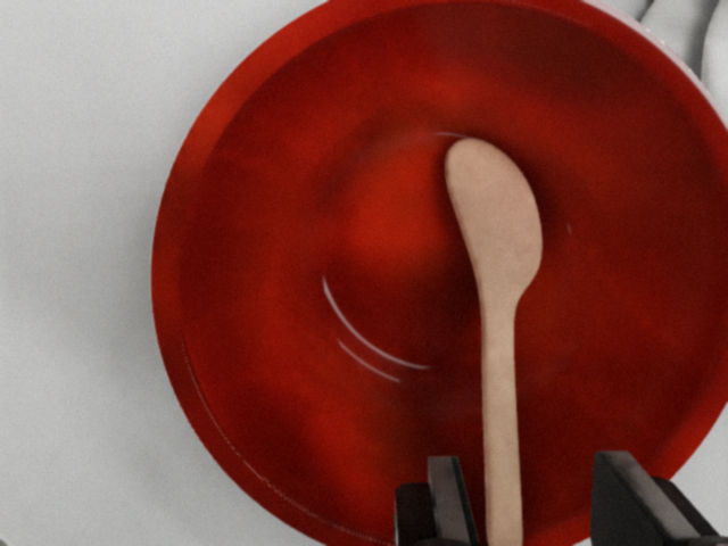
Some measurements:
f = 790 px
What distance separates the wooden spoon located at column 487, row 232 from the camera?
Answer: 23.9 cm.
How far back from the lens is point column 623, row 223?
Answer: 24.0 cm.
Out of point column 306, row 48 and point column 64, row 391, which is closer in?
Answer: Point column 306, row 48.
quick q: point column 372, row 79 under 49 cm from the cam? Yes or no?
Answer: Yes.
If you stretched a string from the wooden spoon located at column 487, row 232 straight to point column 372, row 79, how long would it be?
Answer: 5.7 cm.
